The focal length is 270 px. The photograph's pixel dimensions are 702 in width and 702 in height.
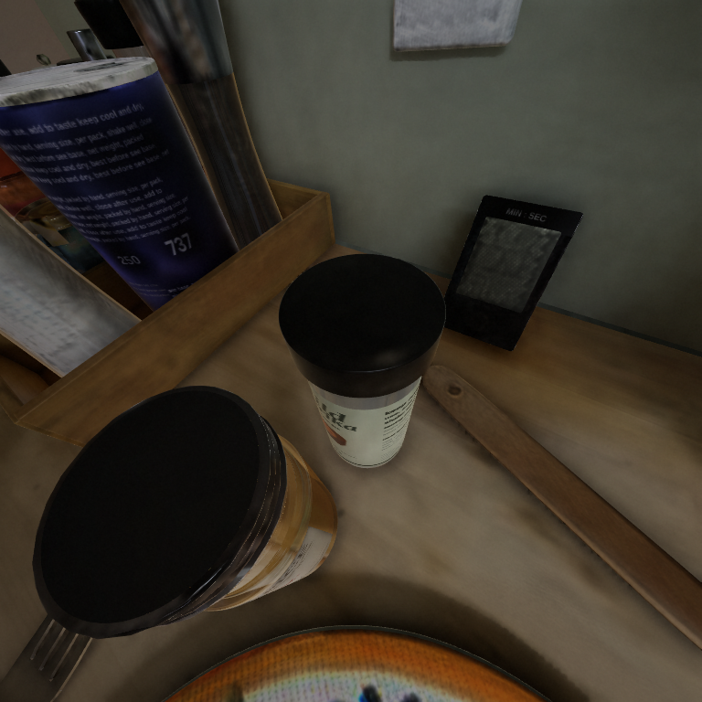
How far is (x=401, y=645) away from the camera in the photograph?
102mm

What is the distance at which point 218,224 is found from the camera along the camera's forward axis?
0.621 feet

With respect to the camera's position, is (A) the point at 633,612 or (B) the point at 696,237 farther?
(B) the point at 696,237

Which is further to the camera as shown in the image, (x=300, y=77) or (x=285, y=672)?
(x=300, y=77)

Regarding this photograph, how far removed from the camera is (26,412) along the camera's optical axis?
13.2cm

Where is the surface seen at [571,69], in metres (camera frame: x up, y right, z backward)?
(0.141, 0.110, -0.134)

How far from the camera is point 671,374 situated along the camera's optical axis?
0.583 feet

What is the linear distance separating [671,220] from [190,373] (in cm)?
32.1

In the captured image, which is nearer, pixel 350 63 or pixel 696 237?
pixel 696 237

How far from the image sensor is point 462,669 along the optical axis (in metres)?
0.097

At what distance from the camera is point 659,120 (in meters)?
0.131

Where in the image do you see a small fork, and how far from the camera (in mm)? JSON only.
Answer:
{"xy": [22, 685], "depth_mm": 113}

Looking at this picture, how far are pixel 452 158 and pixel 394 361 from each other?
0.192m

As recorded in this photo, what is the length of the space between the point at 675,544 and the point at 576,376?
0.092 meters

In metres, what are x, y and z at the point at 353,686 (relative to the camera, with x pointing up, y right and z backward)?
(-0.120, 0.001, -0.097)

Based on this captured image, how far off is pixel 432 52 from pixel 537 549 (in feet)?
0.898

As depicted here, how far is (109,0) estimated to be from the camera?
0.569 feet

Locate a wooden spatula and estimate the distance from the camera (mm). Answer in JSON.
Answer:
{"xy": [660, 569], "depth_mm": 116}

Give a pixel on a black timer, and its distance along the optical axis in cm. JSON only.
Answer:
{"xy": [494, 248], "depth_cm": 17.7}

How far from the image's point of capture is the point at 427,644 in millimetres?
101
